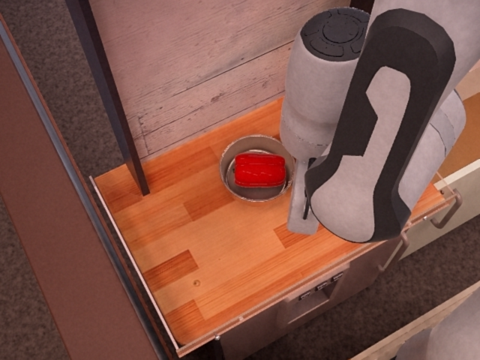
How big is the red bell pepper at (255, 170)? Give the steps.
Physical span: about 7.1 cm
Edge pixels: (232, 170), (285, 170)
Span in the image = 285 - 232 = 53 px
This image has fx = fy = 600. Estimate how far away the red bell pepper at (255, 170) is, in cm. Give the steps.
Distance = focal length * physical span / span in the image = 600 * 7.1 / 53 = 80.4 cm
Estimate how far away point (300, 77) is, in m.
0.556
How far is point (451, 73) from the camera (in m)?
0.381
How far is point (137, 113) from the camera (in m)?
0.744
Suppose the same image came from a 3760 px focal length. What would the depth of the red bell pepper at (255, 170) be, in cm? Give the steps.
Distance = focal length * physical span / span in the image = 3760 * 7.1 / 53 = 503.7 cm
